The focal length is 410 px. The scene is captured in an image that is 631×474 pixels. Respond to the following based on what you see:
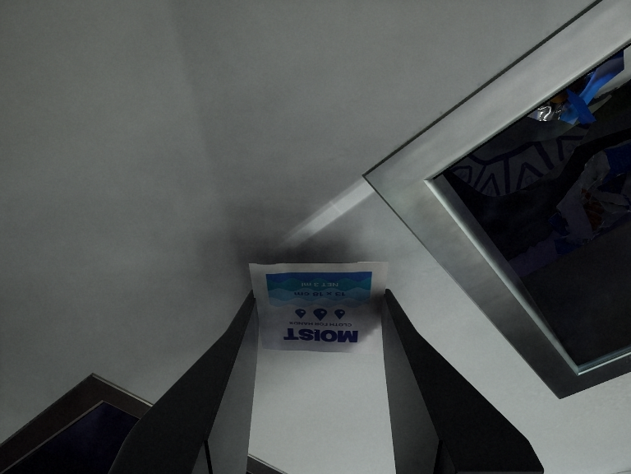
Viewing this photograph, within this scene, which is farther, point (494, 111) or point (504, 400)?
point (504, 400)

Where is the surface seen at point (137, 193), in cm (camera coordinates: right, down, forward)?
(-6.8, -1.6, 15.5)

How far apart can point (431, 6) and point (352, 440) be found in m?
0.244

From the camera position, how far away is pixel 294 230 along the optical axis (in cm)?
16.5

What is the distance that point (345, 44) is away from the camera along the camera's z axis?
0.125m

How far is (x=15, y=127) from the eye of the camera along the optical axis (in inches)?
5.50

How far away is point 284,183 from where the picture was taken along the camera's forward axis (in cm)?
15.3

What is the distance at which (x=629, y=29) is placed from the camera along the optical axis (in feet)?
0.397

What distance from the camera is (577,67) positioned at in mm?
127

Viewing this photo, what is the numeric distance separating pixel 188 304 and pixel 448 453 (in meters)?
0.131

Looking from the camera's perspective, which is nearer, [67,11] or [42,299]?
[67,11]

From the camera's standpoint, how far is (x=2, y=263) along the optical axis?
17.5cm

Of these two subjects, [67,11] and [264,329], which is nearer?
[67,11]

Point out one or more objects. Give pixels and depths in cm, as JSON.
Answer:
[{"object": "blue white wipe packet", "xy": [333, 317], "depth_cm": 16.3}]

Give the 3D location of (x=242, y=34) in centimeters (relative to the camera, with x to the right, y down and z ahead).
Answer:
(-2.2, -6.1, 12.3)

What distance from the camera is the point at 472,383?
8.86 inches

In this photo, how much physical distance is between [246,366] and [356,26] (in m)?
0.115

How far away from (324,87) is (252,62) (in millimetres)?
24
